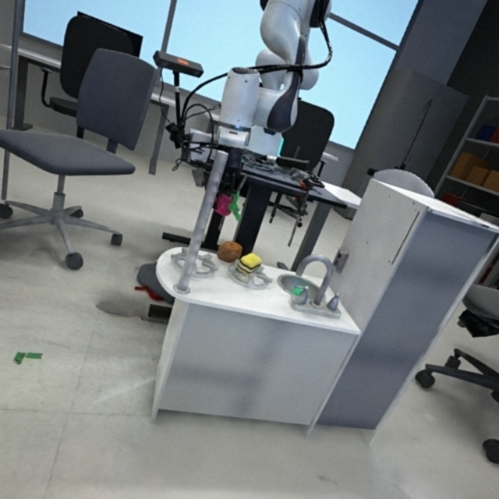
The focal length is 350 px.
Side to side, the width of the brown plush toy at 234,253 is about seven centimetres.
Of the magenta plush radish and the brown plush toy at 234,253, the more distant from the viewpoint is the brown plush toy.
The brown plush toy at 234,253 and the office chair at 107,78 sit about one hundred thirty centimetres from each other.
